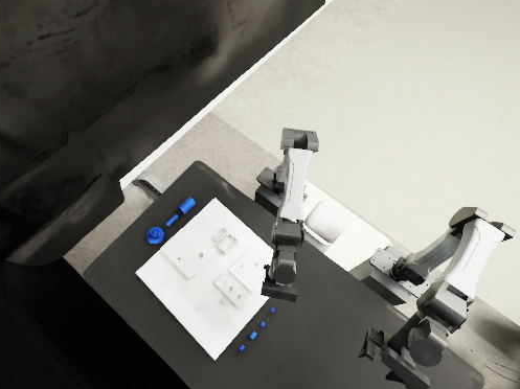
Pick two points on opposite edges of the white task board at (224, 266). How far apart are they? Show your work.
Real size ~ 38.4 cm
Opposite edges: (175, 316), (256, 235)
Size in the image = sqrt((256 - 175)**2 + (316 - 235)**2) = 115 px
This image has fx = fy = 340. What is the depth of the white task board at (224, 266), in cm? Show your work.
Distance = focal length * real size / size in the image = 340 * 38.4 / 115 = 113.5 cm
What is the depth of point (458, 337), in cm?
193.7
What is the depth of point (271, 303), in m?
1.12
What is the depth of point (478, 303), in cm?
201.6
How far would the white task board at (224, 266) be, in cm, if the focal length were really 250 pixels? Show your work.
Distance = focal length * real size / size in the image = 250 * 38.4 / 115 = 83.5 cm
